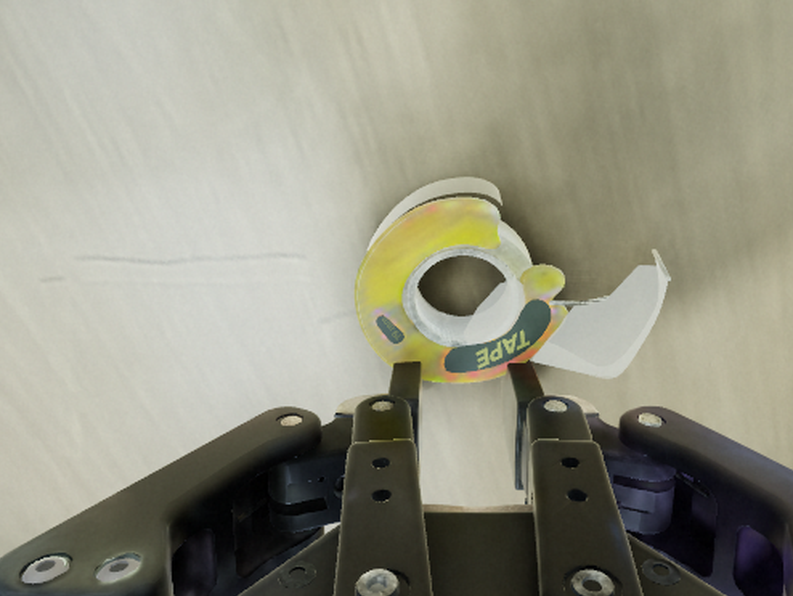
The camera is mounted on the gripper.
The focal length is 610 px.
- In this wrist-cam shot, is the spot at pixel (142,473) on the left or the right side of the fingers?
[A] right
[B] left
- B
- Do we move right or left to line up with the spot at pixel (58,365)?
[A] left
[B] right
- A
- Looking at the wrist feed, should the fingers be moved up or down to point at the spot at pixel (142,473)?
[A] down
[B] up
- A
- Would a 3 centimeters advance of the TCP along its approach vector fall short of the spot at pixel (142,473)?
[A] No
[B] Yes
- A
- i need the depth for the spot at pixel (58,365)
[A] 18.1 centimeters
[B] 11.0 centimeters
- A
